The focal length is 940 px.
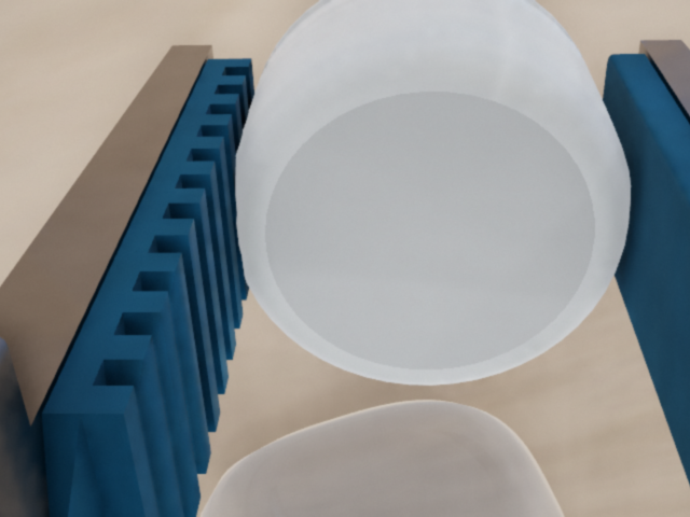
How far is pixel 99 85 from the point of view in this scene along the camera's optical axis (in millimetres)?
134

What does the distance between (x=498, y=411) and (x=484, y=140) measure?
10.3 cm

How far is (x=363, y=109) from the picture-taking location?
6.8cm

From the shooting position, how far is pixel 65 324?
1.93 inches

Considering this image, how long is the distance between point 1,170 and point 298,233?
84 mm

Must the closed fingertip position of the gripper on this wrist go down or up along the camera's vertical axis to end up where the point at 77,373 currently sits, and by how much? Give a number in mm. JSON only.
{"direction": "down", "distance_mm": 17}

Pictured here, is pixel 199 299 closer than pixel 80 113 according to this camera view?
Yes

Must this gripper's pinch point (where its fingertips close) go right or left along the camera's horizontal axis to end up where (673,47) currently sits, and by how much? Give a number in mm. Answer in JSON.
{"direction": "right", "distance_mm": 21}

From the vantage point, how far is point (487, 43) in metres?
0.067

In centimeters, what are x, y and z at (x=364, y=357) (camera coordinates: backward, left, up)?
(-8.1, -0.2, -0.9)

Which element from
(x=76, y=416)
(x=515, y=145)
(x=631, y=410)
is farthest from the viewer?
(x=631, y=410)

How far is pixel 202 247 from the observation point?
62mm

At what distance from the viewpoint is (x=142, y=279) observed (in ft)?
0.177

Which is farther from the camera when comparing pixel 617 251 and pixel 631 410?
pixel 631 410

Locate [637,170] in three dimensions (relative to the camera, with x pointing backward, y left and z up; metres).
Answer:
(-0.072, -0.023, 0.007)

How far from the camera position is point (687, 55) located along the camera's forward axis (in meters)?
0.079

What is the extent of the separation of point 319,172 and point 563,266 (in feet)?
0.069

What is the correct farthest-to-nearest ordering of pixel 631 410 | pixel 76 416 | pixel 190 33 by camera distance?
pixel 631 410 > pixel 190 33 > pixel 76 416

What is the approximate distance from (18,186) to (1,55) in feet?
0.069

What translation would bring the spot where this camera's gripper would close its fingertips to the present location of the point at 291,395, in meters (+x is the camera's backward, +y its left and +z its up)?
(-0.077, 0.017, -0.036)

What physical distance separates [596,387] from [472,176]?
100 mm

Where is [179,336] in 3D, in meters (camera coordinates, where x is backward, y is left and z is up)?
(-0.056, 0.010, -0.005)

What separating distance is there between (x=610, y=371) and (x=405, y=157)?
101 millimetres

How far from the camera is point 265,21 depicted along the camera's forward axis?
128 mm

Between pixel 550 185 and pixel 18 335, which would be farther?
pixel 550 185

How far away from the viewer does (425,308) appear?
0.255 ft

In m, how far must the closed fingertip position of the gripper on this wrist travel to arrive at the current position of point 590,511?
0.115
